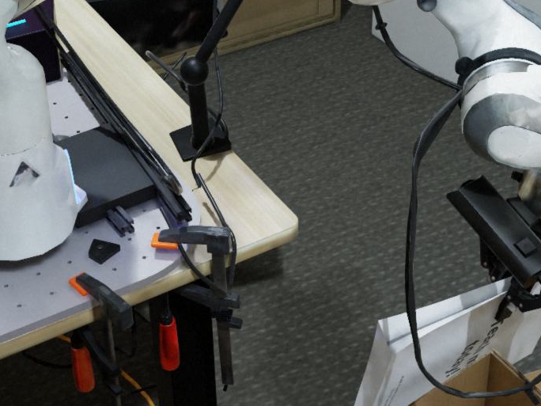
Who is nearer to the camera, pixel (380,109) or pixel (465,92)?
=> Pixel (465,92)
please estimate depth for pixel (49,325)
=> Around 4.7 ft
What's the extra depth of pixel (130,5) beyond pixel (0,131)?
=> Around 2.3 ft
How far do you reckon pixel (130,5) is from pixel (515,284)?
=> Around 3.2 ft
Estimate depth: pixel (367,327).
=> Around 8.2 ft
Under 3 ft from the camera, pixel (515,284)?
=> No
